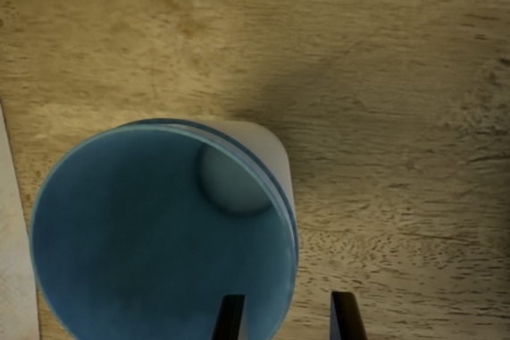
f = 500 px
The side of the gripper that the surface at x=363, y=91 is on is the right.
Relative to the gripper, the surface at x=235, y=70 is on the left.
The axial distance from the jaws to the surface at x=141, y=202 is 0.095 m.
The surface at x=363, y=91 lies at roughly 0.274 m from the camera.
